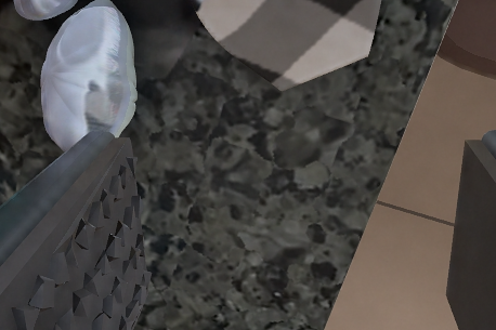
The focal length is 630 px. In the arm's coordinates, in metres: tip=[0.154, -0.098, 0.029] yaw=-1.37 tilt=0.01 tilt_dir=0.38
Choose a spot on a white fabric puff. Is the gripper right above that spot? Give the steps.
White fabric puff: at (79, 99)
Where the gripper would land: (301, 72)
Gap right in the image ≈ -0.057 m
Gap up in the image ≈ -0.002 m
Image right, in the arm's axes = (cos(yaw), sin(yaw)) = (cos(-1.37), sin(-1.37)) = (0.199, -0.980)
Image up, in the arm's axes = (-sin(yaw), cos(yaw)) = (0.980, 0.199)
Move = gap right × image right + gap up × image up = -0.057 × (0.199, -0.980) + (-0.002) × (0.980, 0.199) = (-0.013, 0.055) m
New position = tip + move = (0.154, -0.098) + (-0.013, 0.055) = (0.141, -0.043) m
Length of the move = √((-0.013)² + 0.055²) = 0.057 m
Lined up (within 0.02 m)? 0.057 ≥ 0.02, so no
